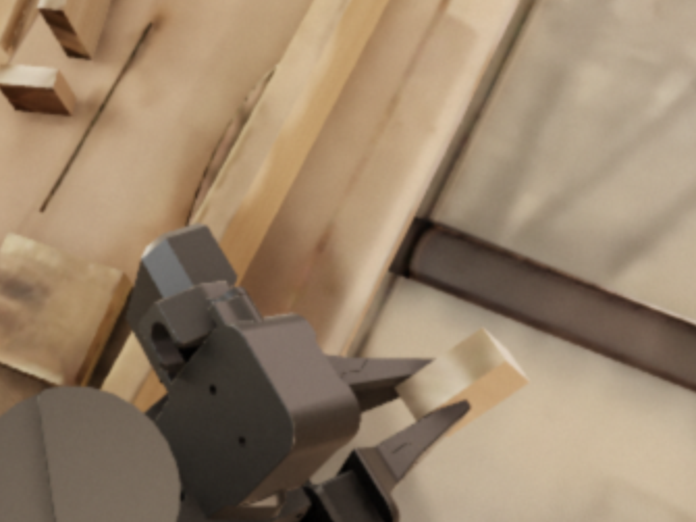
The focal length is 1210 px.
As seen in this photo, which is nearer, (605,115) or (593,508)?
(593,508)

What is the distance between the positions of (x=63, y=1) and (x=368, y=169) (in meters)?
0.280

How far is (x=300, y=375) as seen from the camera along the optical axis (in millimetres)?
381

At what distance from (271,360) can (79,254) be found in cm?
61.2

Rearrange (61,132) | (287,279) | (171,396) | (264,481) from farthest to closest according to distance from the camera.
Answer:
(61,132), (287,279), (171,396), (264,481)

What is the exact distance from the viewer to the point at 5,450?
0.316 m

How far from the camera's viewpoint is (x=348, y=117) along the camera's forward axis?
0.976m

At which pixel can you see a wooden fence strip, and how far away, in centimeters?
(335, 28), 91.2 centimeters

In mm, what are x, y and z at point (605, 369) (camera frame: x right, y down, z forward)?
(185, 78, 899)

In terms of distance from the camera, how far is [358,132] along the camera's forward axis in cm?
97.1

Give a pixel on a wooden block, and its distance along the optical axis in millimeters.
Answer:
(470, 373), 475 millimeters

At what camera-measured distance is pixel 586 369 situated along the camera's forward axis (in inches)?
35.45

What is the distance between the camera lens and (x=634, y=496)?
0.866 metres

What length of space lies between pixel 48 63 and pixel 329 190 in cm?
27.9

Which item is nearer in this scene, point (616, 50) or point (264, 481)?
point (264, 481)

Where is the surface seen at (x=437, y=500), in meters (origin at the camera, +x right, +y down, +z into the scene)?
(0.063, 0.170, 0.877)

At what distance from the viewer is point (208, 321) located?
39.1 cm

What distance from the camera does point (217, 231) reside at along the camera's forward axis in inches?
33.99

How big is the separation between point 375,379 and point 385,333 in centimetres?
45.3
